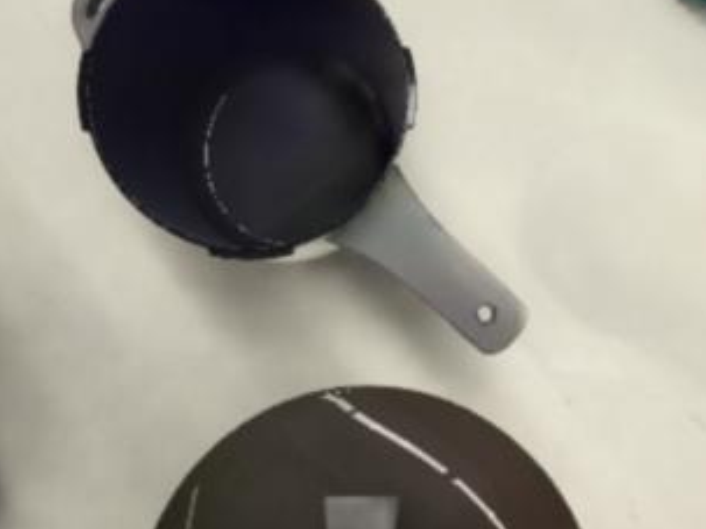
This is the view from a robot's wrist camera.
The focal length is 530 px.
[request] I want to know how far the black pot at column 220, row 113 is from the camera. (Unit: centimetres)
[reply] About 27.9 centimetres.
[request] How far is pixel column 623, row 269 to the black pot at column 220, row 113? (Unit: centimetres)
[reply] Looks like 21.7 centimetres.
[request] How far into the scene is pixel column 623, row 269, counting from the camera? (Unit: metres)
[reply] 0.250 metres or so.
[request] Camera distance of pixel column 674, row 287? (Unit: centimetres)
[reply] 24.6 centimetres.
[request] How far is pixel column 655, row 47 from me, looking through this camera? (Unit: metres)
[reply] The camera is 0.263 metres from pixel column 655, row 47.
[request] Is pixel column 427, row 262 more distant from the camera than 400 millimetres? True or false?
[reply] false
